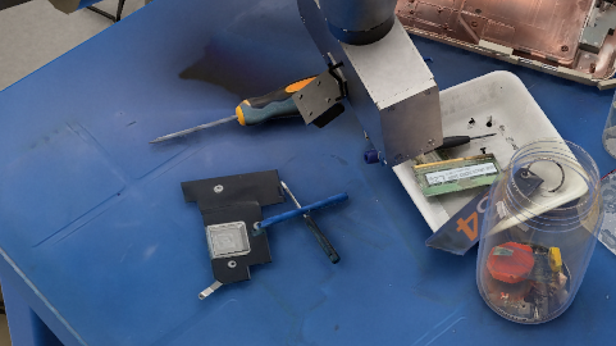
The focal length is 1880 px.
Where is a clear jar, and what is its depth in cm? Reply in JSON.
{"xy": [567, 205], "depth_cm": 133.9}
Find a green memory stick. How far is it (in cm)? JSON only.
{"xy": [480, 164], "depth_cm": 142.5}
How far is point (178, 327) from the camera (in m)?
1.337
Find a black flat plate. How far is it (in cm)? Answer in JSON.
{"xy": [223, 213], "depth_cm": 139.2}
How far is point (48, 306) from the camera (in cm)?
134.5
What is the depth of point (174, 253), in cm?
137.5
